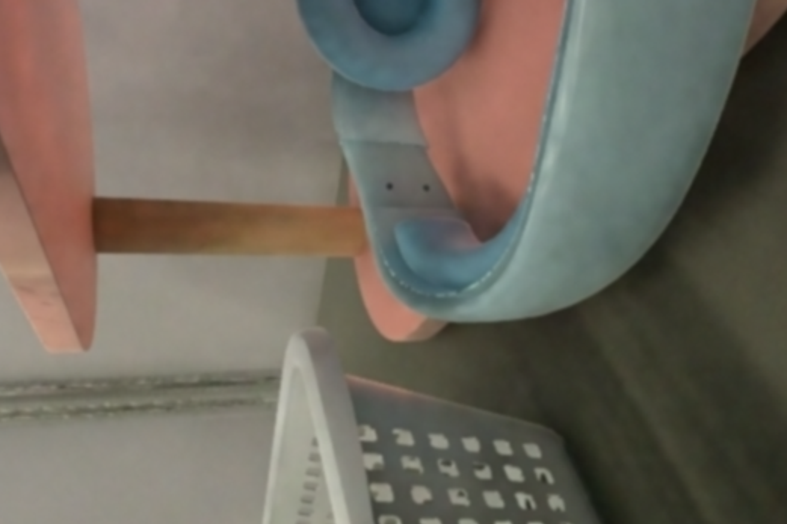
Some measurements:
Left/right offset of point x=635, y=52 with respect to the end effector? A rough figure will do.
right 3 centimeters
can u tell if point x=407, y=142 is left or right of gripper
left
Would the gripper still be short of point x=407, y=142 after advancing 8.1 centimeters in the direction it points?
yes
point x=728, y=366 less than 20 centimeters from the end effector fingertips
yes
